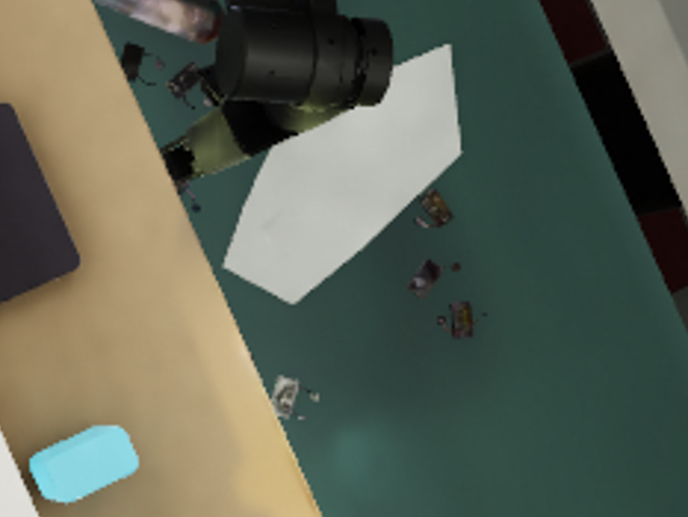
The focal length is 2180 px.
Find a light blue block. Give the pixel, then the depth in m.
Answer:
[75,459], 1.159 m

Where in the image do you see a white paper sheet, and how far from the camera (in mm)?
(344,175), 1844 mm

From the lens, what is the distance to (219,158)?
1.579 metres

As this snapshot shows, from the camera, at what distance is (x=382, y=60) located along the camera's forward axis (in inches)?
55.16

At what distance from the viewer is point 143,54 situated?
1799 millimetres

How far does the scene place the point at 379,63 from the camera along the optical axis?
1.401 meters

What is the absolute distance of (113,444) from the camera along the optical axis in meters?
1.166

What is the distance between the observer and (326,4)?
4.591 ft
